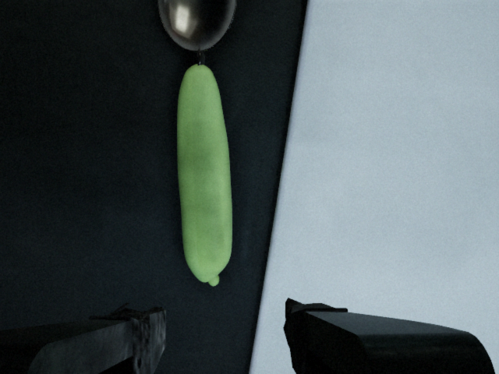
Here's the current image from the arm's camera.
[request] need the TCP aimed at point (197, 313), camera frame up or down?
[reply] down
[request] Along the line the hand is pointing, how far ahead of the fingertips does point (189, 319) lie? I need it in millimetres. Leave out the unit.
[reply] 61
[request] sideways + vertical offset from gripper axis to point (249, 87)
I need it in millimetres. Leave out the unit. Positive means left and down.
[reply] [-8, -74]
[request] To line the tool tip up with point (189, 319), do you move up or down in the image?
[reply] down
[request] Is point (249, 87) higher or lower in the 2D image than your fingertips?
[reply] Higher.
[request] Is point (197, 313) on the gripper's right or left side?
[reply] left
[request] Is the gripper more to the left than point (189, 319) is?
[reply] No.
